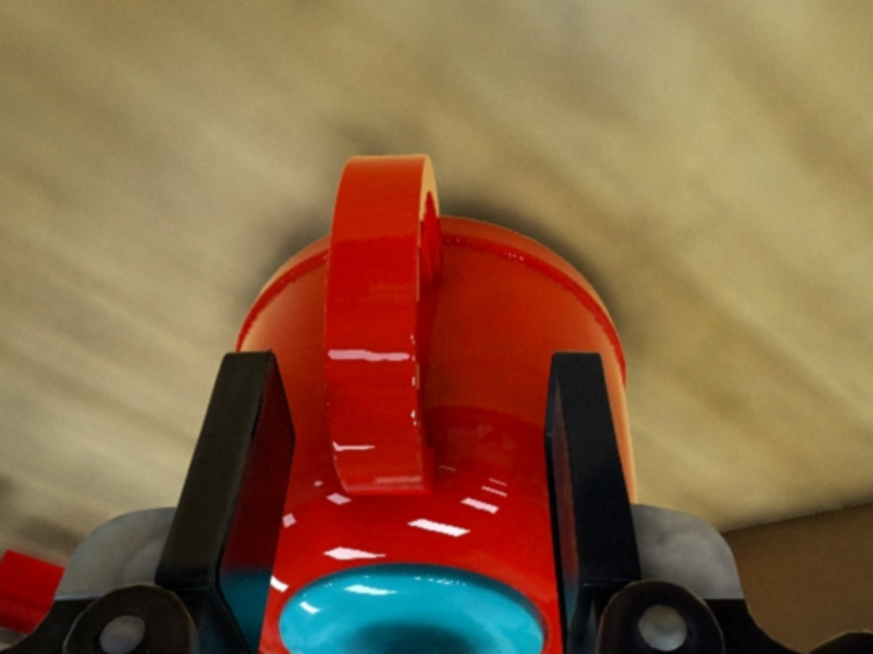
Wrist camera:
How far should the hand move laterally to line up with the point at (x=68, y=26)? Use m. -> left: 0.078 metres
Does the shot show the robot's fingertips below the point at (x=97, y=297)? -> yes
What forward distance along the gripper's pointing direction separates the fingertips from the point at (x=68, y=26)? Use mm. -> 82 millimetres
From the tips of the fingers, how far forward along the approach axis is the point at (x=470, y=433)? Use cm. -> 1.1 centimetres
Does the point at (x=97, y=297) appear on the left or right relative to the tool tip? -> left
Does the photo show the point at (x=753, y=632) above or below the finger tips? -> below
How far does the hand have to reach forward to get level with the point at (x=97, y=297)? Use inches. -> 3.2 inches
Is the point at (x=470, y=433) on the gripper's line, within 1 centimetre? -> no
